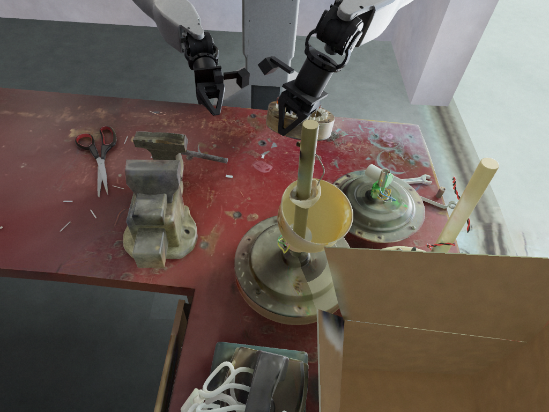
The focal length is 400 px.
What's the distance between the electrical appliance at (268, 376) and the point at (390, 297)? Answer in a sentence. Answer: The direct distance between the electrical appliance at (268, 376) and the point at (390, 297) works out to 7.2 in.
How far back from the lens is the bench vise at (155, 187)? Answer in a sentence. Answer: From where the picture was taken, the bench vise at (155, 187) is about 28.9 in away.
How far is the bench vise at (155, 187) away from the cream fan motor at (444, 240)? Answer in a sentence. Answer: The segment joining the bench vise at (155, 187) and the cream fan motor at (444, 240) has a length of 19.5 in.
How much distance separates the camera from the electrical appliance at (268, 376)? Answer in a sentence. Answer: The distance from the camera to the electrical appliance at (268, 376) is 19.3 in.
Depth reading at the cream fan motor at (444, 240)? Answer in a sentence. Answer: From where the picture was taken, the cream fan motor at (444, 240) is about 22.5 in away.
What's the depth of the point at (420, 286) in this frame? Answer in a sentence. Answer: The camera is separated from the point at (420, 286) by 19.9 in.
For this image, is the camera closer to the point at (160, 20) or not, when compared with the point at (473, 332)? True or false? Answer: False.
